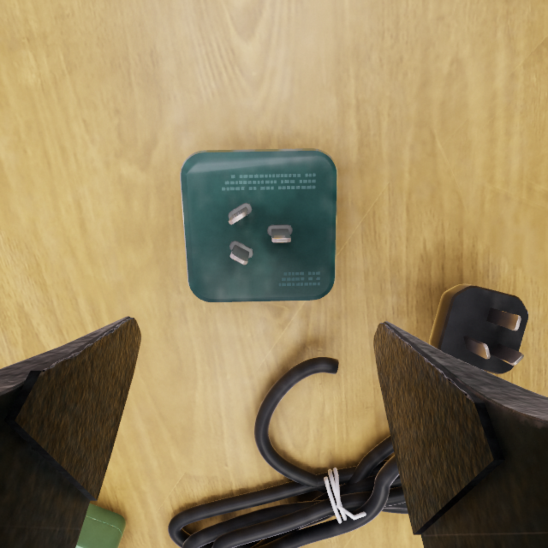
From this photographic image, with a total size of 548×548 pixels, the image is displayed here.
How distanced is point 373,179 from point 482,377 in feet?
0.441

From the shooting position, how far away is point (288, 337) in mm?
229

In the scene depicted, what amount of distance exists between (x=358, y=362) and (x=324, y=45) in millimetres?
159

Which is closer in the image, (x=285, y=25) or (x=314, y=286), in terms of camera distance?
(x=314, y=286)

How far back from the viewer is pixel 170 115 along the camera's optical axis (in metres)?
0.197

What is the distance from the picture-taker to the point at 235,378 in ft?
0.769

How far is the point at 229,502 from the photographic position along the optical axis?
0.814 ft

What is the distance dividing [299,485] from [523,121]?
224 mm

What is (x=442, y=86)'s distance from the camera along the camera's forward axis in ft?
0.645

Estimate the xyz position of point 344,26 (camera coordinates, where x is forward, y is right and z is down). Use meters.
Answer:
(0.189, 0.031, -0.110)

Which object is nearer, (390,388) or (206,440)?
(390,388)

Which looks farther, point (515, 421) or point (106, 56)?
point (106, 56)

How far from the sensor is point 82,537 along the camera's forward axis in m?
0.232

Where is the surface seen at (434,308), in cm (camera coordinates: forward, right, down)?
(22.6, 8.5, 1.8)

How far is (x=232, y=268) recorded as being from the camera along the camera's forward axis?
0.522 ft

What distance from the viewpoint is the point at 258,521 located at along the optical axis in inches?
9.54

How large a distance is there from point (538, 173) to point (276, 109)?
0.430 ft
